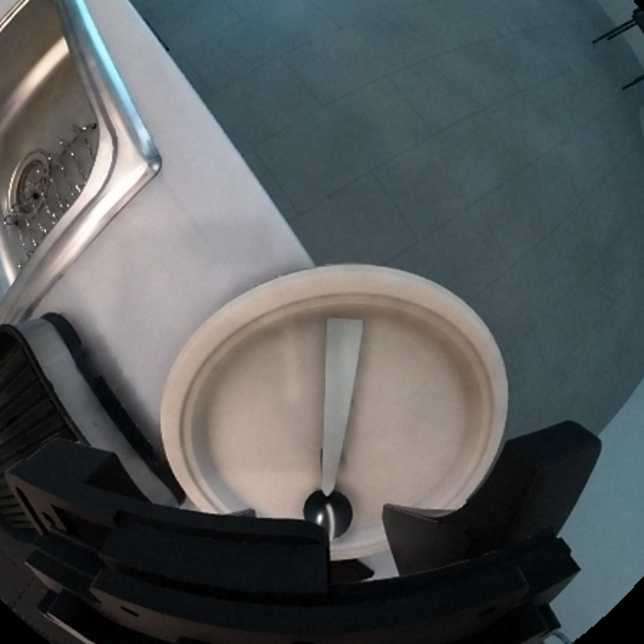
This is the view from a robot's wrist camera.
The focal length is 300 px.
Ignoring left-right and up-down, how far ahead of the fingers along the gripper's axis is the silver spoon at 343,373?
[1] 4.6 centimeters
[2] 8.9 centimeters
[1] 4.6 centimeters
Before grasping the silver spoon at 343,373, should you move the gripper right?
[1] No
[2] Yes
[2] Yes
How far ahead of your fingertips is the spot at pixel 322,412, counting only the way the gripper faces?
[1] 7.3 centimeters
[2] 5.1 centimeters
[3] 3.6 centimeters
[2] 5.1 centimeters
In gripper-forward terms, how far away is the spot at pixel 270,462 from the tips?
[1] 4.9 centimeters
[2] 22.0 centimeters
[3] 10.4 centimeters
[1] 4.9 centimeters
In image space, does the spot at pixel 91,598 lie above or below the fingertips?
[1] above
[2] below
[2] below
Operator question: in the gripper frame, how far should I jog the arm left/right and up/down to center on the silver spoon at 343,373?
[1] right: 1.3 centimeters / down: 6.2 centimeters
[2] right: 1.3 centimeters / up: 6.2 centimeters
[2] right: 1.3 centimeters / up: 6.2 centimeters
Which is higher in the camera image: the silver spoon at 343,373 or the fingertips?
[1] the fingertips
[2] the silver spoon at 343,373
[2] the silver spoon at 343,373
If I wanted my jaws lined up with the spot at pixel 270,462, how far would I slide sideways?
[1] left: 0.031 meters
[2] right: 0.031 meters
[1] left: 0.031 meters
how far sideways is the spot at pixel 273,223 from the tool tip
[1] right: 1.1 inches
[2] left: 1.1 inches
[2] left: 1.1 inches
